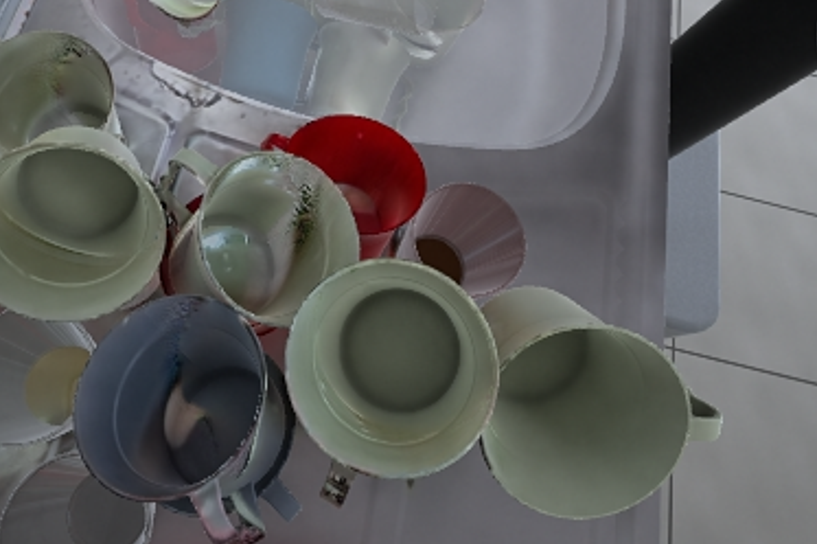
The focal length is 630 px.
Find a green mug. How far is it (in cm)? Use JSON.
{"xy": [564, 428], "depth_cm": 32.0}
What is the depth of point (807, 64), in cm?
68.4
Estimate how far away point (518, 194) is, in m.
0.480
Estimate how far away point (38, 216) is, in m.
0.358
